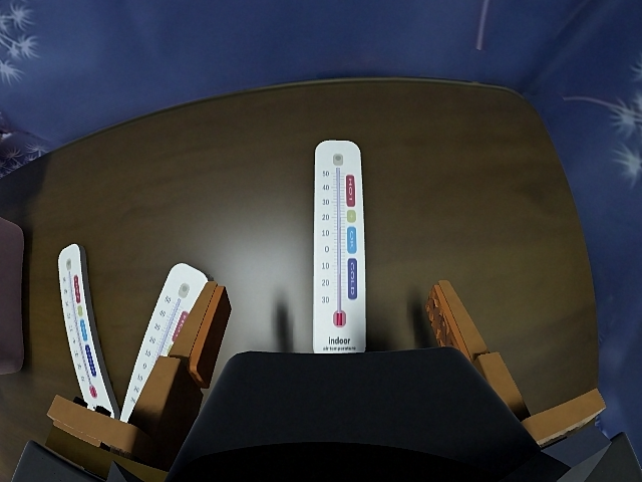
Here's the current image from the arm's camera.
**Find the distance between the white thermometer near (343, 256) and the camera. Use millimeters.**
The depth is 169 millimeters.

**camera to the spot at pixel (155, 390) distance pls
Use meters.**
Looks like 0.055 meters.

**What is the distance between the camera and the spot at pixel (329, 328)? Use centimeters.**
About 15.9 centimeters.

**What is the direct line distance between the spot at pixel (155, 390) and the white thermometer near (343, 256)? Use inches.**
My estimate is 5.1 inches.

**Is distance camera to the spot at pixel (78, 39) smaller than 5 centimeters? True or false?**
false

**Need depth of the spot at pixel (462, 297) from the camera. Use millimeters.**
The camera is 171 millimeters from the spot at pixel (462, 297).

